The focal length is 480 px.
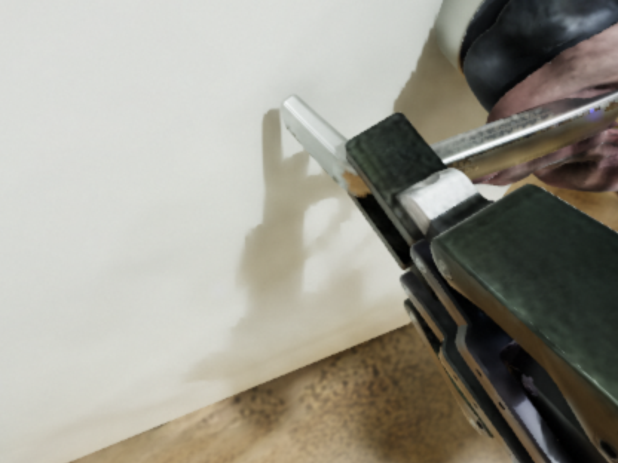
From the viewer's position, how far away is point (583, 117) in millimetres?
158

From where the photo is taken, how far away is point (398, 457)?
100.8 cm

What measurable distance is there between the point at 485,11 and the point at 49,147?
0.158 meters

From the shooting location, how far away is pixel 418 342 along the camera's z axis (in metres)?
1.082

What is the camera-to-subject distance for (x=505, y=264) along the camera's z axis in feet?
0.341

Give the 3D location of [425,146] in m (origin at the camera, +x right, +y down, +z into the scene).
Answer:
(0.033, -0.027, 0.149)

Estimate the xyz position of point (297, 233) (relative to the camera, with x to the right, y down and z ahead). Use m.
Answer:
(-0.012, 0.000, 0.331)

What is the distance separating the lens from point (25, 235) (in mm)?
200

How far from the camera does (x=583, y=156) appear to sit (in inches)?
7.57

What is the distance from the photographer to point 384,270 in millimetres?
534

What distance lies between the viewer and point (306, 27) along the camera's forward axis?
0.161m

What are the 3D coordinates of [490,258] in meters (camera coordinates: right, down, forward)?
(0.036, 0.005, 0.106)

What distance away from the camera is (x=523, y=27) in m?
0.155
